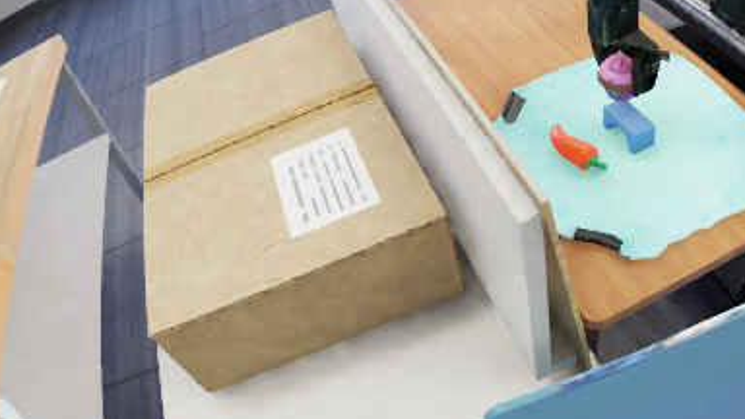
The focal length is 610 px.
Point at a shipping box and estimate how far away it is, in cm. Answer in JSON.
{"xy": [274, 204], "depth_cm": 65.9}
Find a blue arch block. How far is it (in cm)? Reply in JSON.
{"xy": [629, 123], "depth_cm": 62.3}
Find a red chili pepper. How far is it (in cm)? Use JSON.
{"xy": [575, 146], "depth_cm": 61.9}
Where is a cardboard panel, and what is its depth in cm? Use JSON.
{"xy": [567, 295], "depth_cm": 48.9}
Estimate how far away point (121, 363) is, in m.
1.440
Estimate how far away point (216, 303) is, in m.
0.580
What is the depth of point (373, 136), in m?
0.702
